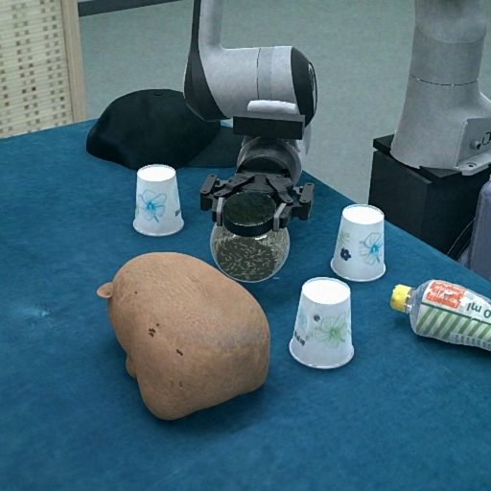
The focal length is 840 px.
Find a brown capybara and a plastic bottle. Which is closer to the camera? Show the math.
Brown capybara: at (199, 310), depth ≈ 82.0 cm
Plastic bottle: at (449, 312), depth ≈ 93.9 cm
Compare the depths: 82.0 < 93.9
Answer: brown capybara
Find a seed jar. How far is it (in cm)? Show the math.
Pixel: (255, 258)
Edges: (211, 249), (287, 256)
Size in the image = √((287 - 211)² + (256 - 249)²) = 76 px
Physical size ≈ 9.3 cm
Depth = focal length · physical size / size in the image = 840 · 9.3 / 76 = 102.8 cm
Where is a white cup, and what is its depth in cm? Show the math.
Pixel: (328, 320)
Edges: (321, 277), (321, 369)
Size in the image = 369 - 277 = 92 px
Physical size ≈ 10.2 cm
Depth = focal length · physical size / size in the image = 840 · 10.2 / 92 = 93.1 cm
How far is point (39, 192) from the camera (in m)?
1.28
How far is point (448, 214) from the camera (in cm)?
139.6
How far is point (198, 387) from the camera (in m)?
0.81
